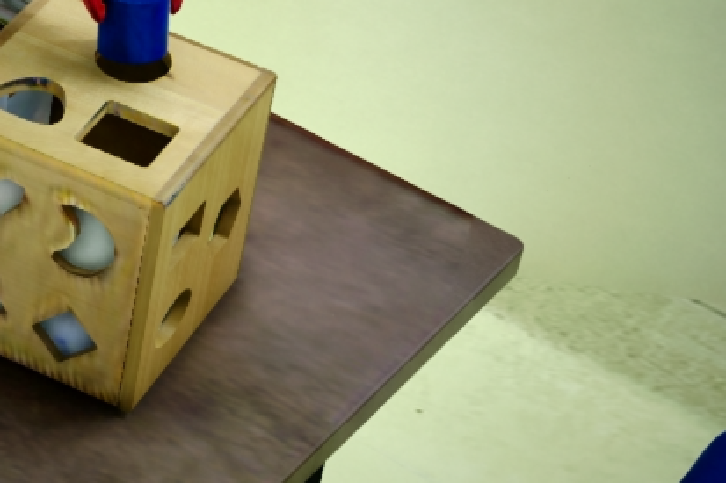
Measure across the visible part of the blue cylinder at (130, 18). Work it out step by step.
Physical span ≈ 3.3 cm
Edges: (105, 18), (168, 20)
Span in pixels = sqrt((168 - 105)^2 + (20 - 18)^2) = 63 px
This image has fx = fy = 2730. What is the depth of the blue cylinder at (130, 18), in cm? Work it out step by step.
Distance from the camera = focal length * physical span / span in pixels = 2730 * 3.3 / 63 = 143.0 cm
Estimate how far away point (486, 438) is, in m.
2.545
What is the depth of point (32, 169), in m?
1.362
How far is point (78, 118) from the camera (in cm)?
138.0
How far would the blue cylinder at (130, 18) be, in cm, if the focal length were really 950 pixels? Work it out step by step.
Distance from the camera = focal length * physical span / span in pixels = 950 * 3.3 / 63 = 49.8 cm
